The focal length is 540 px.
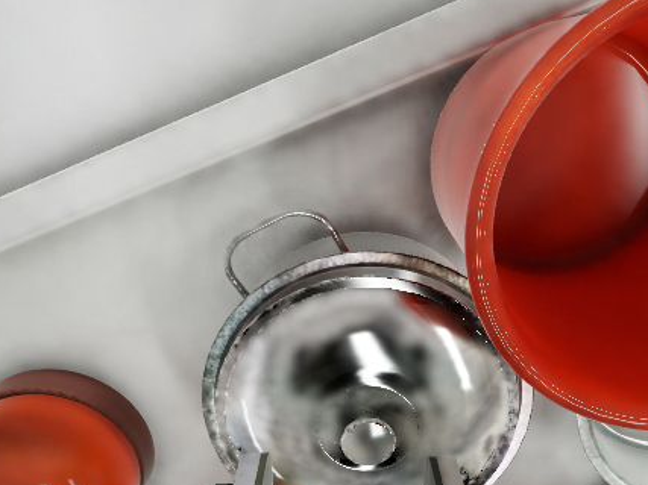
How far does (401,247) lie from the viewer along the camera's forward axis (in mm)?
164

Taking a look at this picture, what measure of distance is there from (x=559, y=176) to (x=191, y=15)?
12.7cm

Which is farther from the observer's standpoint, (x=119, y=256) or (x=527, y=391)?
(x=119, y=256)

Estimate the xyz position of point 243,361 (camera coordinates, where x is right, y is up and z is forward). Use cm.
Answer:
(-2.3, -3.4, 15.3)

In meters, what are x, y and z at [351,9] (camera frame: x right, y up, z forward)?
(0.009, 0.072, 0.167)

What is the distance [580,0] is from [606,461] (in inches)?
5.71

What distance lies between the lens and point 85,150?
0.601 feet

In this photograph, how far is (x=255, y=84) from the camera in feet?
0.57

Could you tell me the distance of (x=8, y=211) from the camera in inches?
6.22

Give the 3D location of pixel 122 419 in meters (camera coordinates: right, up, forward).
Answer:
(-0.074, -0.065, 0.198)

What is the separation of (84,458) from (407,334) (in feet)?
0.39

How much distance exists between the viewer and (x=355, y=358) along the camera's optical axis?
0.15 metres

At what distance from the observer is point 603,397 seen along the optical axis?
11.0 cm

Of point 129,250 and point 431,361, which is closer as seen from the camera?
point 431,361

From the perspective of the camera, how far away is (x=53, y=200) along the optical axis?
156 mm

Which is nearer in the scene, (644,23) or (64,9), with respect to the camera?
(644,23)

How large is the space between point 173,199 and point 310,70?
0.07m

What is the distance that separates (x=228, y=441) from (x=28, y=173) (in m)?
0.11

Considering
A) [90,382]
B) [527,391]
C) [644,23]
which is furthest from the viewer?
[90,382]

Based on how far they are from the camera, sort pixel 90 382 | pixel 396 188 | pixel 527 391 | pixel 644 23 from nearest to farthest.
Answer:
pixel 644 23 → pixel 527 391 → pixel 396 188 → pixel 90 382

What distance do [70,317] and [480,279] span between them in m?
0.16

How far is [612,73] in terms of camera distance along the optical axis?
162 millimetres

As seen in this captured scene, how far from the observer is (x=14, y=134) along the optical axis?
18.2cm
